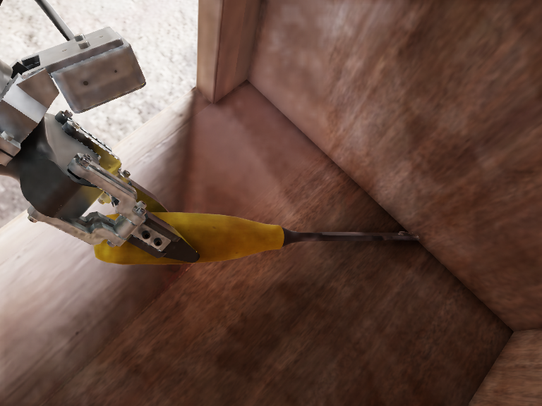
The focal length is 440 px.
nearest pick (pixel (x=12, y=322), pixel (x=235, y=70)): Pixel (x=12, y=322)
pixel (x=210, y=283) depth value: 38.2 centimeters
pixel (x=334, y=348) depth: 38.3 centimeters
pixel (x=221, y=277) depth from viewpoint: 38.5 centimeters
